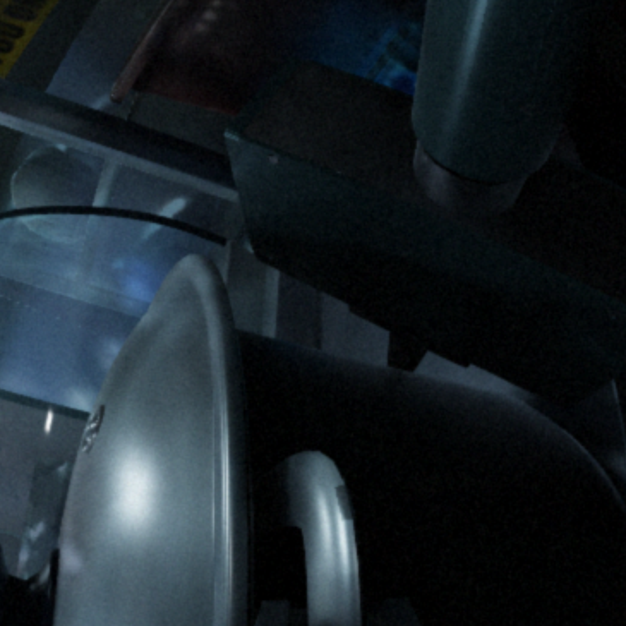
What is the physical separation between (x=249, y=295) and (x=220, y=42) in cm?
27.1

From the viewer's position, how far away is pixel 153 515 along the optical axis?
0.395 ft

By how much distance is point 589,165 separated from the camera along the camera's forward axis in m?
0.835

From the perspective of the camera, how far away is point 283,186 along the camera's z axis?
17.9 centimetres

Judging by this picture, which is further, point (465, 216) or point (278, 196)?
point (278, 196)

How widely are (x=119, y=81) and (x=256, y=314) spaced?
0.293 m

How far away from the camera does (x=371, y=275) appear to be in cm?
20.1

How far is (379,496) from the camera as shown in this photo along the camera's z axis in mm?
150

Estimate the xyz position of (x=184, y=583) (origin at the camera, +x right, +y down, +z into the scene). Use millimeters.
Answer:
(-26, 56, 104)

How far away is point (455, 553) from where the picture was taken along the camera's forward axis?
147 mm

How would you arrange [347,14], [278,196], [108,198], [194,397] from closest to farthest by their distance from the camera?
[194,397]
[278,196]
[347,14]
[108,198]

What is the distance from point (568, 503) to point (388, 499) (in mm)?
83

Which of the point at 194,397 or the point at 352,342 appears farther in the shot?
the point at 352,342

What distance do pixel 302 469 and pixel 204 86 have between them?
538mm

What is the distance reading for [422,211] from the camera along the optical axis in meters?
0.154

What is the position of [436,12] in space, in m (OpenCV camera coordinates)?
(0.026, -0.062, 0.102)

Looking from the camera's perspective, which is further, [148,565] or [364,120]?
[364,120]

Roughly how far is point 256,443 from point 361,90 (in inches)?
4.62

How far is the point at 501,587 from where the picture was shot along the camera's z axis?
14.5 centimetres

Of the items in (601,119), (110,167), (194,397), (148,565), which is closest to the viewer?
(148,565)

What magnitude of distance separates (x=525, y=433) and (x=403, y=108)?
0.451ft

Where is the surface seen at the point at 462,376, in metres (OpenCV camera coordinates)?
(0.101, 0.044, 0.366)

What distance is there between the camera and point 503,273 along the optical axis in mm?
157
